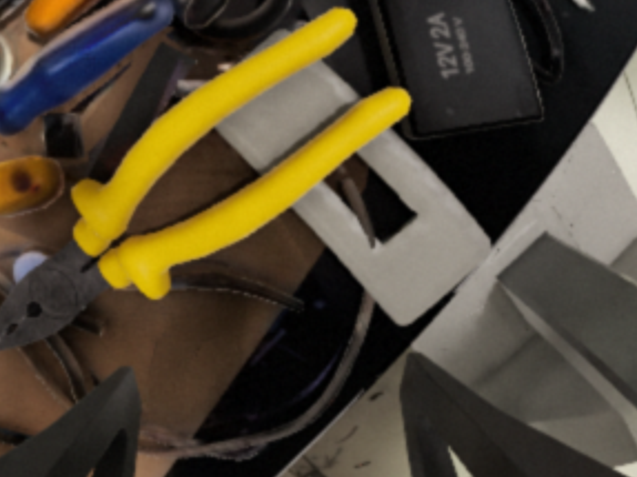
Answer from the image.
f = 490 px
The yellow handled pliers at 154,251 lies at a distance from the yellow screwdriver at 14,185 of about 69 mm.
The distance from the camera to the yellow screwdriver at 14,185 is 175 mm.
Seen from the camera, the yellow handled pliers at 154,251 lies at a depth of 181 mm.
Along the camera's viewing axis, pixel 223,447 is 227 mm out.
Relative to the camera, pixel 269,464 sits at a depth of 245 mm.
When pixel 431,72 and pixel 236,471 are compared by distance to the camera, the closer is pixel 431,72.
